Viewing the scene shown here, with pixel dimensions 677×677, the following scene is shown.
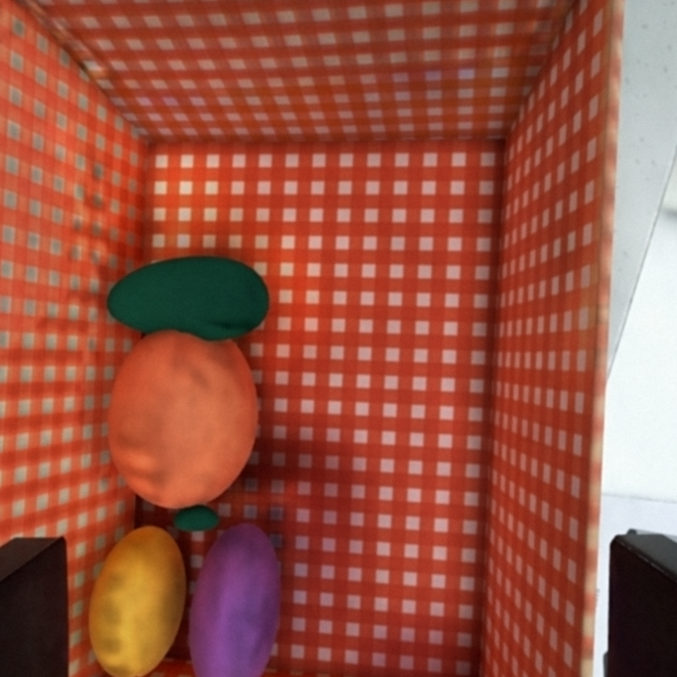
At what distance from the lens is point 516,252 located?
0.817ft

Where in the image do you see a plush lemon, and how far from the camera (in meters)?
[128, 575], 0.244 meters

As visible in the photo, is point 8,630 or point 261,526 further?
point 261,526

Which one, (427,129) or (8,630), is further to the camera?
(427,129)

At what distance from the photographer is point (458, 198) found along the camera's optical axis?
0.28 metres

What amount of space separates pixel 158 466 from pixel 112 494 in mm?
49

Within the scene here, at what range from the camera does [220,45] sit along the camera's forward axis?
0.23 meters

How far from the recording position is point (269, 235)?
28.5cm

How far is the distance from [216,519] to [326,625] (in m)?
0.07

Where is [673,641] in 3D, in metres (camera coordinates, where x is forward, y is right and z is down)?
(0.073, 0.035, 0.031)

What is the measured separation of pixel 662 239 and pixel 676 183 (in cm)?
5.8

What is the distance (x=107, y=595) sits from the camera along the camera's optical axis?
24.0 cm

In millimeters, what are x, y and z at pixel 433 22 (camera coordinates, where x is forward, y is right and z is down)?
(217, 29, -94)

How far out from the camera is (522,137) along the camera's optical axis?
0.25 metres

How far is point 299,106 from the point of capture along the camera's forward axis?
0.26m

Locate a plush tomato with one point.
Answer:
[164,439]

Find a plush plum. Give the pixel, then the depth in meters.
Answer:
[244, 611], 0.233 meters

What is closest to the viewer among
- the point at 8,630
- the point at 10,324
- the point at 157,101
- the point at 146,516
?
the point at 8,630

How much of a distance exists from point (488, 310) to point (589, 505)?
11.1 centimetres

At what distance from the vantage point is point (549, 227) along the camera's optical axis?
0.708ft
